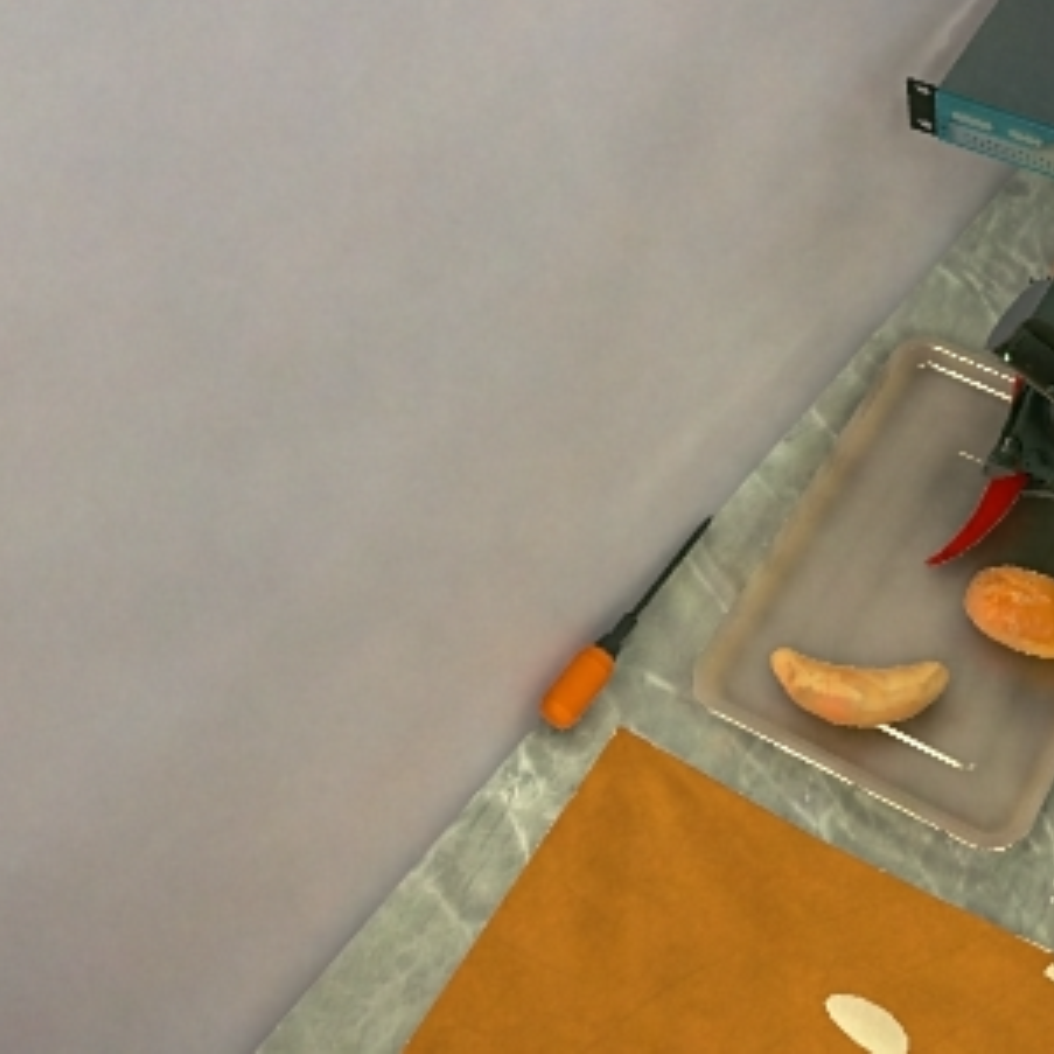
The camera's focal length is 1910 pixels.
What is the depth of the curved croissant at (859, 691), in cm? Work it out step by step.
Actual size ≈ 9.9 cm
Edge pixels: (784, 684), (934, 698)
Size in pixels = sqrt((934 - 784)^2 + (698 - 684)^2) = 151 px
Distance = focal length * actual size / size in pixels = 1910 * 9.9 / 151 = 125.2 cm
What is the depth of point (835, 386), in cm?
143.0
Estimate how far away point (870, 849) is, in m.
1.229
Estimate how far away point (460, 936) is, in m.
1.218
